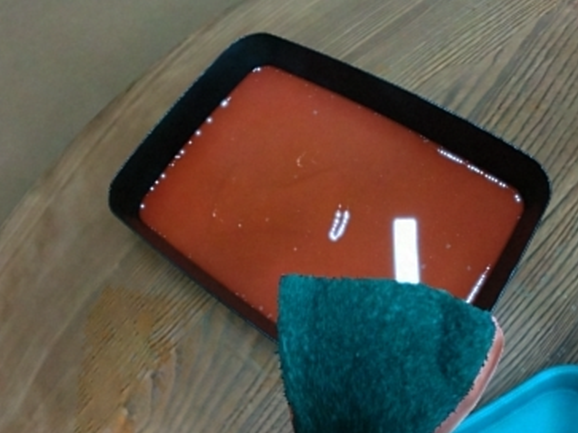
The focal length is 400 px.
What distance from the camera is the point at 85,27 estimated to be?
309 mm

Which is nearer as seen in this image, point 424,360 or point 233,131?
point 424,360

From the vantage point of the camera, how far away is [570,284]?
0.727ft

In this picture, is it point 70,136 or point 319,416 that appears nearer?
point 319,416

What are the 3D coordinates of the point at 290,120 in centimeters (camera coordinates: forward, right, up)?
(30.9, 0.0, 7.6)

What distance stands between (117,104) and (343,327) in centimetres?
38.4

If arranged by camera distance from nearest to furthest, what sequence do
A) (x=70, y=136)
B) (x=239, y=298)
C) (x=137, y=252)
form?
(x=239, y=298), (x=137, y=252), (x=70, y=136)

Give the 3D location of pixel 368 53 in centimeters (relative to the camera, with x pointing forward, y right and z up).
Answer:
(33.2, 6.6, 14.8)

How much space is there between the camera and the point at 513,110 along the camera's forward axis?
0.28 m

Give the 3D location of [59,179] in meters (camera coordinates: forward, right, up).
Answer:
(0.363, -0.236, 0.043)

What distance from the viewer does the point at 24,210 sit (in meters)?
0.36

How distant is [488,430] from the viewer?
198 mm

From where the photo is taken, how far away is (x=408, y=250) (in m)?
0.25

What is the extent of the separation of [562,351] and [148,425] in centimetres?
29.9

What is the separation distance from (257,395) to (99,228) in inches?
7.82

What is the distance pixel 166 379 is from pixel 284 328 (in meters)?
0.22

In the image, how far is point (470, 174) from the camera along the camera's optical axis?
0.26m

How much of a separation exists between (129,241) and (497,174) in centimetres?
28.8

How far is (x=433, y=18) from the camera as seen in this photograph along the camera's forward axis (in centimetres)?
33.7

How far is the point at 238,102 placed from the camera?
1.076 ft

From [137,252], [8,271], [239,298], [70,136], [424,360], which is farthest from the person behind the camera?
[70,136]

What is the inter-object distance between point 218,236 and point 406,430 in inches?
8.99

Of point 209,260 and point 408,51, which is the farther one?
point 408,51
